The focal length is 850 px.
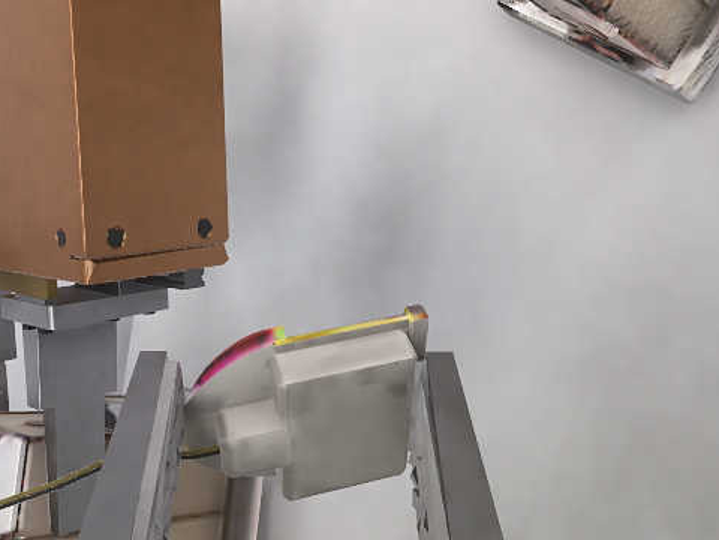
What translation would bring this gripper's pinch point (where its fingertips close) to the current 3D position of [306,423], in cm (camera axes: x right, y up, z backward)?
(0.2, -0.5, 0.3)

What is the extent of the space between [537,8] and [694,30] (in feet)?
0.176

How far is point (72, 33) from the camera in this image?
185 mm

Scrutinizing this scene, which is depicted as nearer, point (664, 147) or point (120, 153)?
point (120, 153)

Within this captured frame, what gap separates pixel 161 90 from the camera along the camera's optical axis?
0.204 m

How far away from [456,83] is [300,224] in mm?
87

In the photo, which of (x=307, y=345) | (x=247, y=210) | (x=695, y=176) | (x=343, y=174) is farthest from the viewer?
(x=247, y=210)

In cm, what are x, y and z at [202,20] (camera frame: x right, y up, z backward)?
(-3.9, 6.3, -21.2)

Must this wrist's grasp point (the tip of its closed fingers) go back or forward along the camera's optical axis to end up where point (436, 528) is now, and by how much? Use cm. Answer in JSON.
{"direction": "back", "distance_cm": 2.8}

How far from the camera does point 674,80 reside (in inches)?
9.59

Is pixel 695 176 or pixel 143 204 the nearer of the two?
pixel 143 204

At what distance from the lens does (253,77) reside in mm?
382

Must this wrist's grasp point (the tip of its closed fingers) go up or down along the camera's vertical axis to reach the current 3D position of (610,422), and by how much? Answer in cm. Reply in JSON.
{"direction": "down", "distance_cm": 2.5}

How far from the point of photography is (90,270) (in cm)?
19.3

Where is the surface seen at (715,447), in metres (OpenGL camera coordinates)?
(0.097, -0.048, -0.237)

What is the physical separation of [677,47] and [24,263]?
18.6 centimetres

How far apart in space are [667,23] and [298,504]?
0.705 feet

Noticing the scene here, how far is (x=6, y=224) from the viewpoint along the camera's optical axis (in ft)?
0.704

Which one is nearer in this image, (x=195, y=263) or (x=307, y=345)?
(x=307, y=345)

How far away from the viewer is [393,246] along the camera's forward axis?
31.8 centimetres

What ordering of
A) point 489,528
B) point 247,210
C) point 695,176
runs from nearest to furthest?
point 489,528
point 695,176
point 247,210

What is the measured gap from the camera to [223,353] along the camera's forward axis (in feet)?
0.457

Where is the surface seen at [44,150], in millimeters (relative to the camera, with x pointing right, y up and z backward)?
(-75, 28, -198)

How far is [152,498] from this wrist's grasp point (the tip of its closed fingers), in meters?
0.034

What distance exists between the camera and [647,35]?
0.229 metres

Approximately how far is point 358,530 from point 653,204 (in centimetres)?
15.4

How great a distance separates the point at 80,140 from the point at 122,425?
87 mm
